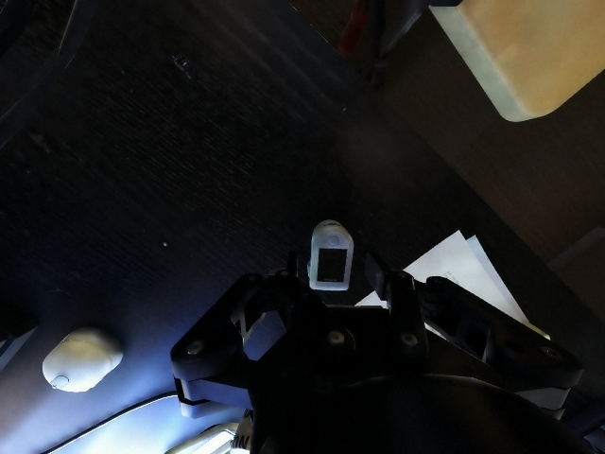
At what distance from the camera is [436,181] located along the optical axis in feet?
0.599

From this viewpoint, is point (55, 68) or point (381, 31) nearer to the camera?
point (55, 68)

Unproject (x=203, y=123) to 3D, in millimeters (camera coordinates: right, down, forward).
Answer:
(-87, -91, 171)

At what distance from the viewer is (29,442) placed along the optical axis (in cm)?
29.2

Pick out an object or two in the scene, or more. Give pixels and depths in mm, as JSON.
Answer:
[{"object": "white computer mouse", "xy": [71, 356], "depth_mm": 206}]

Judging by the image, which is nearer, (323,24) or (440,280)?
(440,280)

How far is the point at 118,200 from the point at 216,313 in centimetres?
18.9

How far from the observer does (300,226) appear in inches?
7.71

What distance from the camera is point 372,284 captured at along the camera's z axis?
0.148 m

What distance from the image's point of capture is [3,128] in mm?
63

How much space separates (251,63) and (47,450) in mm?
595

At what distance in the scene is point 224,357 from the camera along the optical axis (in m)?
0.066

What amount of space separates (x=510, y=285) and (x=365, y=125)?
235mm

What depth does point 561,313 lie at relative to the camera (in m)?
0.222

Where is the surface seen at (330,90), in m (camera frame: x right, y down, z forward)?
(0.023, -0.115, 0.163)

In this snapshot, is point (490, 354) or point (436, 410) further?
point (490, 354)

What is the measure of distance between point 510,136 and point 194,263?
1.285 metres

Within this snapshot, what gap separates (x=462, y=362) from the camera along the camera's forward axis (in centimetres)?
6.5
